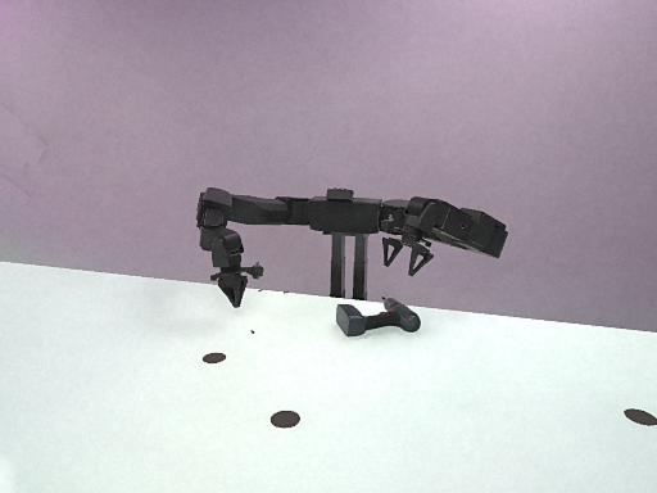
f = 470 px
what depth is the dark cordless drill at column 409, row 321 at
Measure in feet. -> 4.0 feet
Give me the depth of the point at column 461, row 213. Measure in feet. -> 4.3 feet
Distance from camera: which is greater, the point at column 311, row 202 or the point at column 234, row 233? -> The point at column 311, row 202
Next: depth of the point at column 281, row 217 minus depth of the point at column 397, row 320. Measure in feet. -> 1.5 feet
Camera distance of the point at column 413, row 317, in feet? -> 4.0 feet
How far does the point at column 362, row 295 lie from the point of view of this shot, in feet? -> 6.2 feet
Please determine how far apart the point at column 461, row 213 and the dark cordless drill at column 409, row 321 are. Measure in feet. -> 1.1 feet
